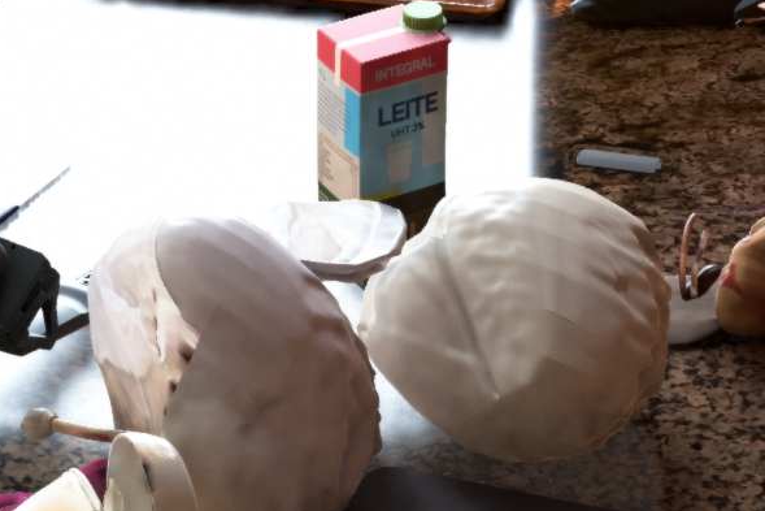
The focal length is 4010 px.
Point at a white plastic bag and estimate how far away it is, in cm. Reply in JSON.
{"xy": [250, 419], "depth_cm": 283.0}
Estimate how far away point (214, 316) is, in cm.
285.1
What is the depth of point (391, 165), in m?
3.13
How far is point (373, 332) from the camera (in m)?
3.00
